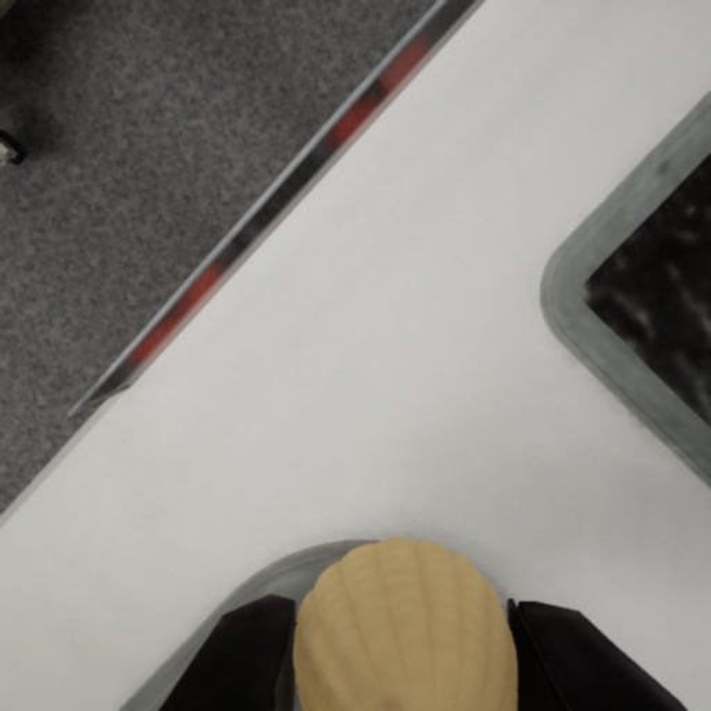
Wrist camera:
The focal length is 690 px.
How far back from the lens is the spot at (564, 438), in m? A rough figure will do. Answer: 0.15
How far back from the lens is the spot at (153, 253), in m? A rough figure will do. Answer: 0.78
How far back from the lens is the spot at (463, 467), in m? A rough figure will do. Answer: 0.15
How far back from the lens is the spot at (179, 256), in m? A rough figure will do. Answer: 0.78
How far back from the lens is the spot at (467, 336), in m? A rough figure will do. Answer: 0.14
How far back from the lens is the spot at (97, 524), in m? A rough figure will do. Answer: 0.15
